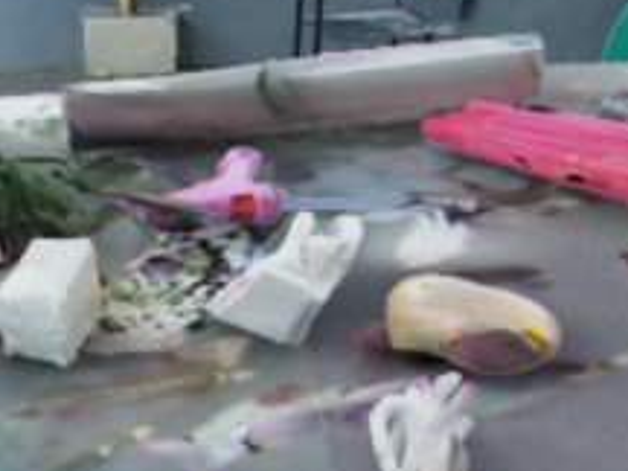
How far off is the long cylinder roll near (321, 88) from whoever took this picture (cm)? 77.6
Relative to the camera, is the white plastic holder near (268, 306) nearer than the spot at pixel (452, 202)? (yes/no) Yes.
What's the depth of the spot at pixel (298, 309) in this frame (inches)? 17.3
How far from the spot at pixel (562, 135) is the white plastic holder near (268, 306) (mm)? 306
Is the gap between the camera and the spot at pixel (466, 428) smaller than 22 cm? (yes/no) No.
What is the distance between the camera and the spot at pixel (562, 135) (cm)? 66.0
